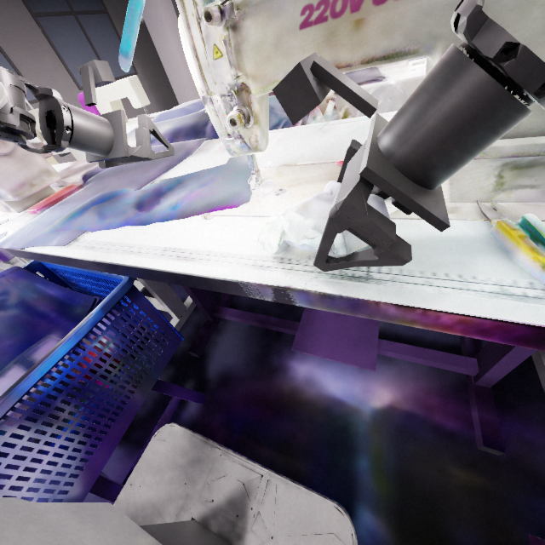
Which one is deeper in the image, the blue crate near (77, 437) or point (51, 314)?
Between point (51, 314) and the blue crate near (77, 437), the greater distance from the camera belongs to point (51, 314).
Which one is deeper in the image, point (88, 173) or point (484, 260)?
Between point (484, 260) and point (88, 173), the greater distance from the camera belongs to point (88, 173).
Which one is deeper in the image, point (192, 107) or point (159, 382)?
Between point (159, 382) and point (192, 107), the greater distance from the camera belongs to point (192, 107).
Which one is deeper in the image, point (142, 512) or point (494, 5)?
Between point (494, 5) and point (142, 512), the greater distance from the camera belongs to point (142, 512).
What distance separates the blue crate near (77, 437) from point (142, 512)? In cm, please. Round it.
The blue crate near (77, 437) and point (142, 512) are 21 cm apart.
